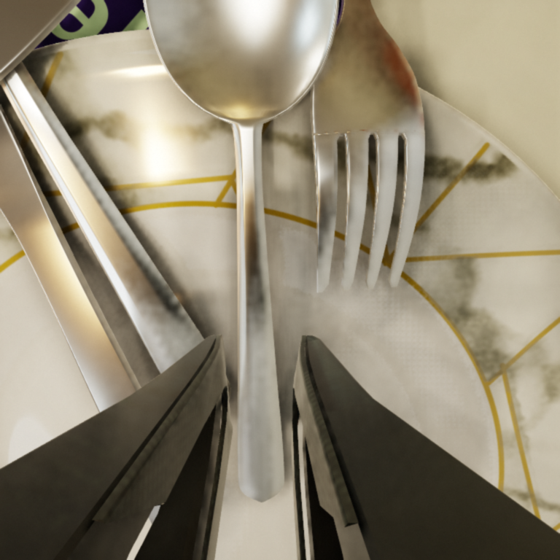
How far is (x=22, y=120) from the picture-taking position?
8.8 cm

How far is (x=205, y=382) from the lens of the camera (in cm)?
6.9

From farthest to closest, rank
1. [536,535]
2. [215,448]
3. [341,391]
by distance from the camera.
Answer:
[215,448], [341,391], [536,535]

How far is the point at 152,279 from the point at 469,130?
0.085 m

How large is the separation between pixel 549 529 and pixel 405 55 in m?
0.113

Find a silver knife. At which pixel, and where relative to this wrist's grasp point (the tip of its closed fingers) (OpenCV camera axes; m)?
(15, 185), offset (-0.058, -0.041, 0.001)

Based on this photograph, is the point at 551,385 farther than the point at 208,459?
Yes

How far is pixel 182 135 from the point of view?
0.098 metres

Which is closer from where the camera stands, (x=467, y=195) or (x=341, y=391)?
(x=341, y=391)

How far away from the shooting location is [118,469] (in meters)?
0.042

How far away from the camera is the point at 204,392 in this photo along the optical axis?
69mm

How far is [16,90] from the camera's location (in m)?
0.085

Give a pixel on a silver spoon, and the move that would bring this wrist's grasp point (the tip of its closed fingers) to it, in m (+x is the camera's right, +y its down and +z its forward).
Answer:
(215,60), offset (-0.009, -0.066, -0.007)

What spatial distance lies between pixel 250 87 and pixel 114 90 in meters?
0.032

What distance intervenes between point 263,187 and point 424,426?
8.9cm

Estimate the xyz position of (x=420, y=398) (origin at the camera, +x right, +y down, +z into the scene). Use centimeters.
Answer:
(4.3, 3.6, 12.5)

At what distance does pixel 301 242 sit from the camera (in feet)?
0.356

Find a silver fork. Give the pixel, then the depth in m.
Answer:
[359,108], 0.087 m

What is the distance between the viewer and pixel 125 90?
0.093m

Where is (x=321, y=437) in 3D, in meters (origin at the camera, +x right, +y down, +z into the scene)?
(0.005, 0.019, 0.049)
